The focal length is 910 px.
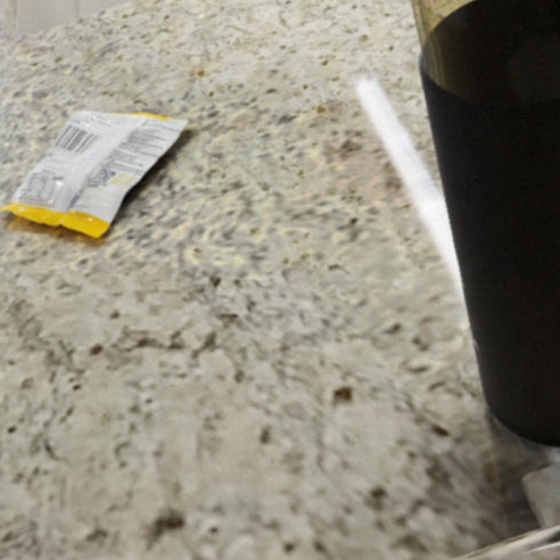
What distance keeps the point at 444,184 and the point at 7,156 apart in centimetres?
41.6

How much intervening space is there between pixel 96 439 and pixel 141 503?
0.05 m

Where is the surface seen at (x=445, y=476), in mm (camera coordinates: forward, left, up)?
(359, -65, -77)

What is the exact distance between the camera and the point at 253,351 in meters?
0.44

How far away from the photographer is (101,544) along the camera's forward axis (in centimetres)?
38.3

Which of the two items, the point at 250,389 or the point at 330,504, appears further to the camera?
the point at 250,389

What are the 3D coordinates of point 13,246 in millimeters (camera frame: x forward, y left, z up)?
(554, 158, 20)

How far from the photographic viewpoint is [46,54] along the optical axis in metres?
0.73

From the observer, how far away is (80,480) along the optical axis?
1.345 feet

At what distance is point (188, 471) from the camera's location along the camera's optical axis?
397 millimetres

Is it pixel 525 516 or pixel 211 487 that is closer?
pixel 525 516

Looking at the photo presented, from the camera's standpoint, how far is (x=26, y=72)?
719 mm

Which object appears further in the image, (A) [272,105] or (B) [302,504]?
(A) [272,105]

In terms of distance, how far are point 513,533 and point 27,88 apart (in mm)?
515

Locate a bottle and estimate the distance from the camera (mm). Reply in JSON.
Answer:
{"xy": [558, 18], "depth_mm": 227}

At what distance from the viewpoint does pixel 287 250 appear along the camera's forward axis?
48.3cm

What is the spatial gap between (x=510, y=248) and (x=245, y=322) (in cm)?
19.3

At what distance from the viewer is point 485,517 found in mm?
342
